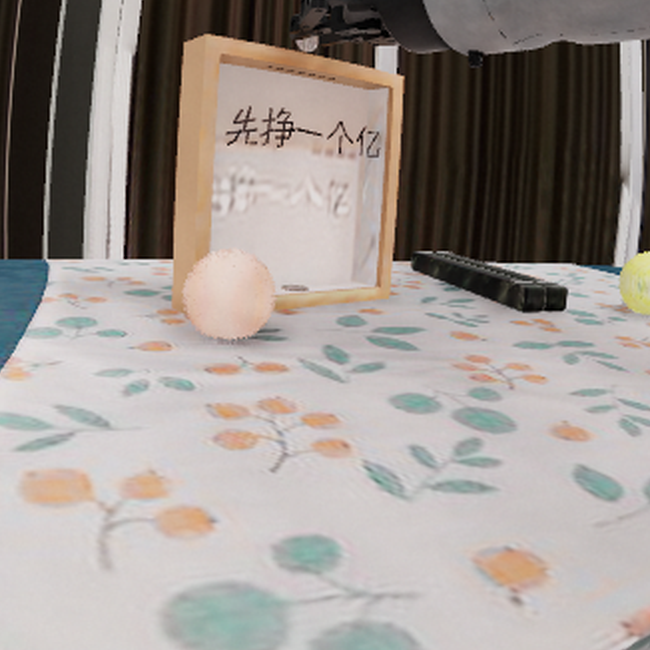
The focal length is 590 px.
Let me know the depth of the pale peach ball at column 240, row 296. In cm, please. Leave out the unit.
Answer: 38.7
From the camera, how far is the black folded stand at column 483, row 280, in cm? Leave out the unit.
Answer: 62.8
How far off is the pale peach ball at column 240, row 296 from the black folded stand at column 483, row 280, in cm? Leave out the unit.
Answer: 33.4
